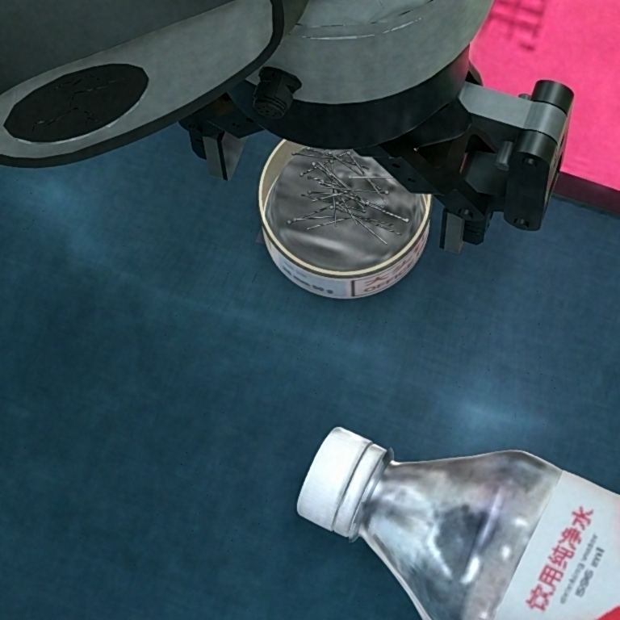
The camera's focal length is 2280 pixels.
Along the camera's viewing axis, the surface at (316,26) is 55.1 cm out.
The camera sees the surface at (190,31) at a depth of 48.0 cm.
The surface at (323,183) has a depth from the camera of 76.4 cm.
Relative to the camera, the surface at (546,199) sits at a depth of 68.8 cm.
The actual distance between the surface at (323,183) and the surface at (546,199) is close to 10.2 cm.
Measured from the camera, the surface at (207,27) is 48.2 cm away.
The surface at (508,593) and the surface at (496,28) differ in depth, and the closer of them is the surface at (508,593).
